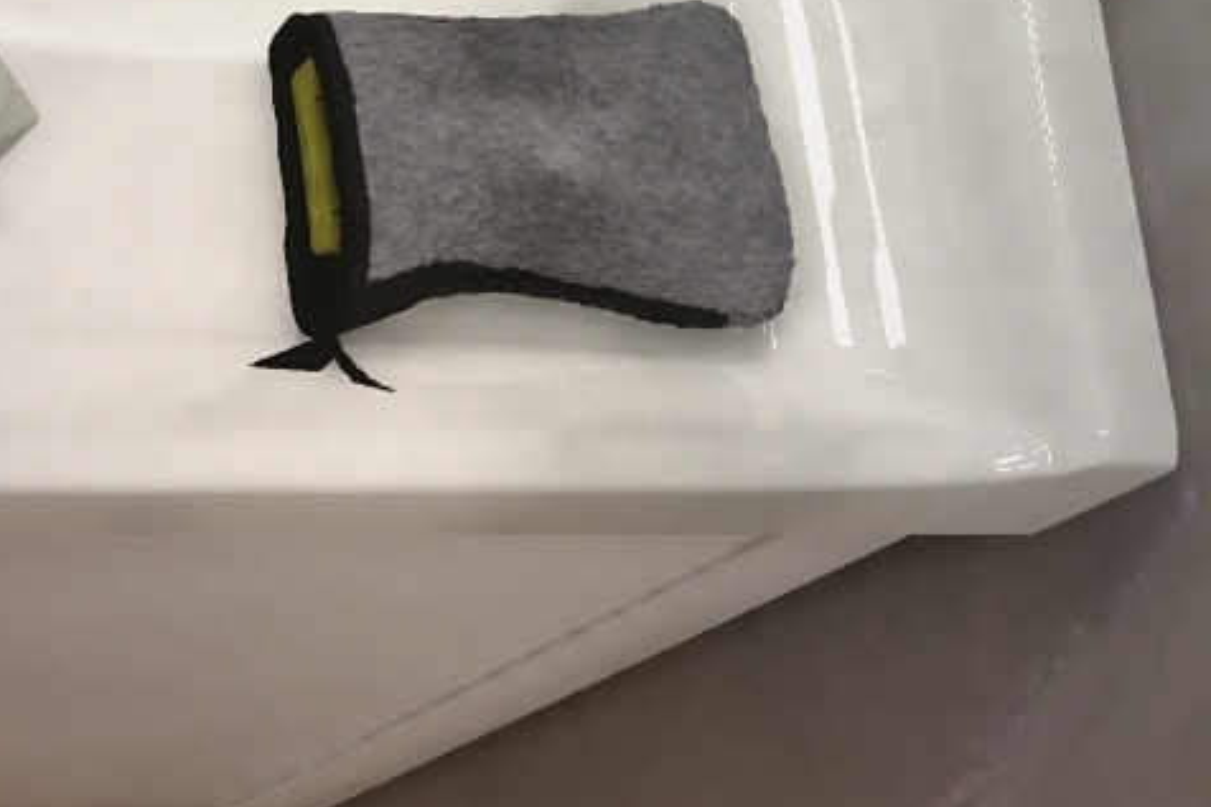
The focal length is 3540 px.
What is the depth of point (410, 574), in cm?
108.3
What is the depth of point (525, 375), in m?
0.991
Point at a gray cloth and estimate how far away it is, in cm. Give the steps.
Location: (545, 184)
Edges: (285, 203), (785, 189)
Size in pixels = √((785 - 285)² + (203 - 189)²) = 500 px
Actual size ≈ 14.8 cm
Depth = focal length × actual size / size in pixels = 3540 × 14.8 / 500 = 104.8 cm
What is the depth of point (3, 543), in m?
0.989
